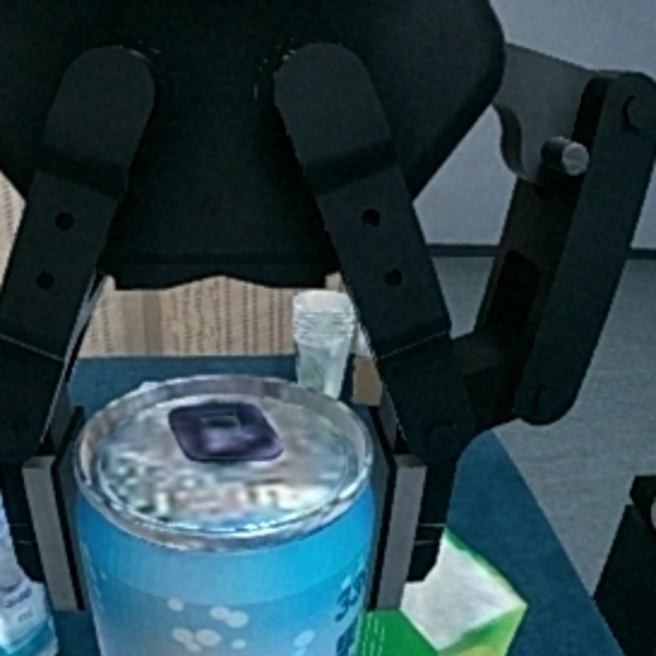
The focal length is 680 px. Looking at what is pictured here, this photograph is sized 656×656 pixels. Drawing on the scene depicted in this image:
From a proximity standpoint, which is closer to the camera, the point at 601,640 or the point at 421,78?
the point at 421,78

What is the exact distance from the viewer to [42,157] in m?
0.079

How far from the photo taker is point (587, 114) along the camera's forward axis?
9.6 cm

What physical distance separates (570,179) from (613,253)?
0.044 ft

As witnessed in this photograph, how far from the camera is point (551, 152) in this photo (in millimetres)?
98

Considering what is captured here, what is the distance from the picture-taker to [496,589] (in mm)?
358

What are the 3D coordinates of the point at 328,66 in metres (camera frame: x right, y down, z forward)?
(0.001, -0.032, 0.079)

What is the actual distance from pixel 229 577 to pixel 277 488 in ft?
0.059

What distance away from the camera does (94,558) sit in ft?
0.338

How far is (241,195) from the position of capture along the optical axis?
92 mm

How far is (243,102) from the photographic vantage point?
8.7cm

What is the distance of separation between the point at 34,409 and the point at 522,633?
484 millimetres

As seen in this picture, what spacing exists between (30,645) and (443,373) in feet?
1.343

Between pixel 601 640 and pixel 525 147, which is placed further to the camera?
pixel 601 640

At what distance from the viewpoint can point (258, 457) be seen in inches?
4.53

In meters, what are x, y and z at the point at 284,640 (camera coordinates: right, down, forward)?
(-0.006, 0.051, 0.104)

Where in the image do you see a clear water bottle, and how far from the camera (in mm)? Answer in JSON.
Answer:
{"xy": [6, 597], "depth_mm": 366}
